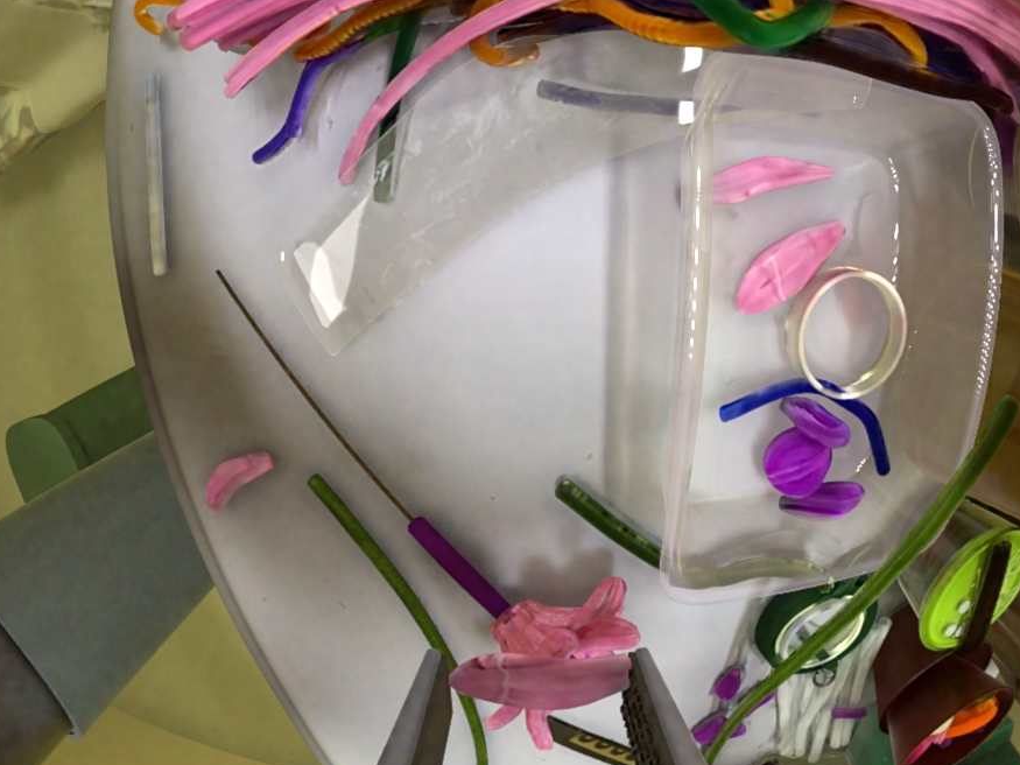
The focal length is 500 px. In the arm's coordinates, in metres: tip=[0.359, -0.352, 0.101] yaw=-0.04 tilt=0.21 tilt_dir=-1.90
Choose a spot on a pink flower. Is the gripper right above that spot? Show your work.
Pink flower: pixel (584, 629)
Where the gripper would land: (545, 539)
Gap right in the picture ≈ 0.017 m
Gap up in the picture ≈ -0.023 m
Picture right, in the arm's axes = (cos(yaw), sin(yaw)) = (cos(-0.04), sin(-0.04)) = (0.999, -0.040)
Picture up, in the arm's axes = (-sin(yaw), cos(yaw)) = (0.040, 0.999)
Move = gap right × picture right + gap up × picture up = 0.017 × (0.999, -0.040) + (-0.023) × (0.040, 0.999) = (0.016, -0.024) m
Target = tip + move = (0.359, -0.352) + (0.016, -0.024) = (0.375, -0.376) m
Length of the move = √(0.016² + (-0.024)²) = 0.029 m
Lined up (within 0.02 m)? 0.029 ≥ 0.02, so no
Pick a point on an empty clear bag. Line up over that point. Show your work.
Empty clear bag: pixel (398, 225)
Where the gripper would land: (545, 539)
Gap right in the picture ≈ -0.050 m
Gap up in the picture ≈ 0.130 m
Picture right, in the arm's axes = (cos(yaw), sin(yaw)) = (cos(-0.04), sin(-0.04)) = (0.999, -0.040)
Picture up, in the arm's axes = (-sin(yaw), cos(yaw)) = (0.040, 0.999)
Move = gap right × picture right + gap up × picture up = -0.050 × (0.999, -0.040) + 0.130 × (0.040, 0.999) = (-0.045, 0.132) m
Target = tip + move = (0.359, -0.352) + (-0.045, 0.132) = (0.314, -0.220) m
Length of the move = √((-0.045)² + 0.132²) = 0.139 m
Already lined up (within 0.02 m)? 0.139 ≥ 0.02, so no
